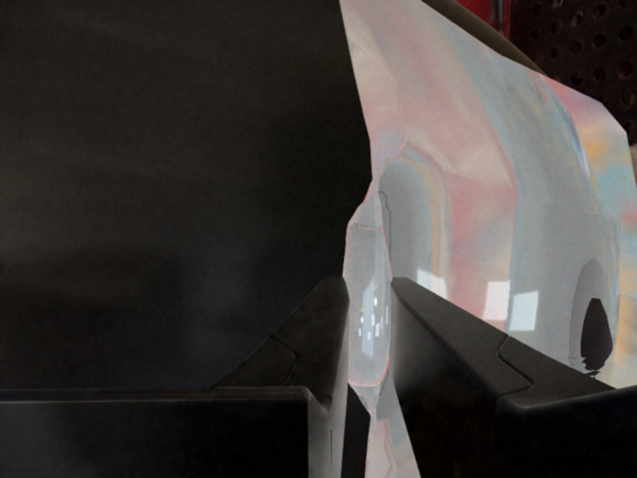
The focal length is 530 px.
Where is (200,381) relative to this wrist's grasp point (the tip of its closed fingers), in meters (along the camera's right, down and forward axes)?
(-0.038, 0.022, 0.021)

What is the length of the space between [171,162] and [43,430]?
3.86 inches

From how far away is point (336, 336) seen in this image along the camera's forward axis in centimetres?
7.5

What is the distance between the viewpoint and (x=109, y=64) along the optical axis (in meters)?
0.121

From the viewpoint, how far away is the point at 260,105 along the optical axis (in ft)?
0.458

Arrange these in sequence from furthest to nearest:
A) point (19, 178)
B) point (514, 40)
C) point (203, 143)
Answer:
point (514, 40), point (203, 143), point (19, 178)

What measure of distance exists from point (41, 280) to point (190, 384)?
0.043 metres

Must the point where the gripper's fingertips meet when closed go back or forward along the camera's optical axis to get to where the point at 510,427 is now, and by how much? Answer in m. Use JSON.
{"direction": "back", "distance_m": 0.055}

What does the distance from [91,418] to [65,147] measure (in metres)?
0.095

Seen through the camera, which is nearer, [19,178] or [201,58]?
[19,178]

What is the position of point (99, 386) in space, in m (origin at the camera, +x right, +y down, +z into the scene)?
(-0.050, 0.034, 0.120)

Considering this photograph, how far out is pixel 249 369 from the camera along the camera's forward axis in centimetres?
6.5

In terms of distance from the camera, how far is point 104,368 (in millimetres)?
120

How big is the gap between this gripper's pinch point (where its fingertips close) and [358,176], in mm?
53

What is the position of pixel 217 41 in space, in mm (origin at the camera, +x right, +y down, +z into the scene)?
(-26, -51, 136)

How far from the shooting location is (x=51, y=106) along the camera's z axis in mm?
114

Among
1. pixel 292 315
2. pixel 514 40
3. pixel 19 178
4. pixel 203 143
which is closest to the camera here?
pixel 292 315

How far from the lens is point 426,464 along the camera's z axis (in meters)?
0.083

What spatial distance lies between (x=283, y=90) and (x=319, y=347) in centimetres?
9.2

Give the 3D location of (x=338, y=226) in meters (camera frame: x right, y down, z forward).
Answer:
(0.006, -0.004, 0.149)

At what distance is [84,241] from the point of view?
0.117 m

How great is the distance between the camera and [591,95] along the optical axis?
1.314ft

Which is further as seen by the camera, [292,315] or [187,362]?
[187,362]

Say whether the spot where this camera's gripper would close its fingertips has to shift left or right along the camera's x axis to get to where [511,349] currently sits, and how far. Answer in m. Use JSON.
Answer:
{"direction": "right", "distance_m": 0.017}

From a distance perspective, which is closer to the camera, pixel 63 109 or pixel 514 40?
pixel 63 109

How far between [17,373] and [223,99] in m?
0.079

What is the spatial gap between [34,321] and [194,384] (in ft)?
0.131
